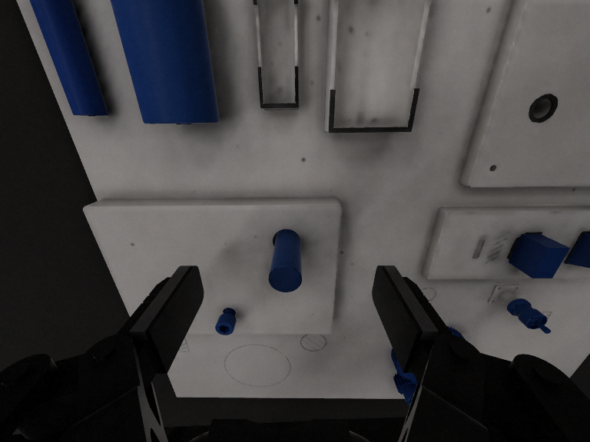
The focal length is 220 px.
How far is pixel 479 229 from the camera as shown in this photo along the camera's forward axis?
0.136 m

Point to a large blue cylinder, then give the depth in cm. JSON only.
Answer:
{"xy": [162, 60], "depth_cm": 8.3}

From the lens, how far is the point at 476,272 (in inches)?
5.87

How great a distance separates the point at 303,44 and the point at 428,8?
52 mm

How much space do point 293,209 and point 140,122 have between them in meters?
0.097

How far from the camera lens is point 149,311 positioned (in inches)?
3.04

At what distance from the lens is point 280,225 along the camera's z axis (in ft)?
0.429

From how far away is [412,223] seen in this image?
0.144m

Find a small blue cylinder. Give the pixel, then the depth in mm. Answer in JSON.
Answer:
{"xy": [226, 327], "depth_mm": 153}

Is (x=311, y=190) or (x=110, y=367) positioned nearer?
(x=110, y=367)

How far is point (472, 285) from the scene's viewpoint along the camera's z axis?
0.164m

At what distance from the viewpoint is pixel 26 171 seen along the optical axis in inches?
5.52

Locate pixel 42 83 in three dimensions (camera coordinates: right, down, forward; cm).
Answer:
(-13.7, -7.5, 12.0)

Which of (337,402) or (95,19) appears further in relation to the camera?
(337,402)

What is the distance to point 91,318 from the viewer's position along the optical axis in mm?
194

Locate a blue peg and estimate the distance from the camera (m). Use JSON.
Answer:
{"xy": [289, 245], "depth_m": 0.116}

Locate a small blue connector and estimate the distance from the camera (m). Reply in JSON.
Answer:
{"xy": [534, 315], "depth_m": 0.142}

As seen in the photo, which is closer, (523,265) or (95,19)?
(95,19)

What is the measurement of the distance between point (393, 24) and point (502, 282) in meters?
0.185

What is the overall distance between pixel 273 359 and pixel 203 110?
20.7cm

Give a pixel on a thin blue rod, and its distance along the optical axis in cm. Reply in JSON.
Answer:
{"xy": [64, 41], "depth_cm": 9.7}

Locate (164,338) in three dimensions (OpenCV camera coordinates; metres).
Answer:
(-0.046, 0.042, 0.078)
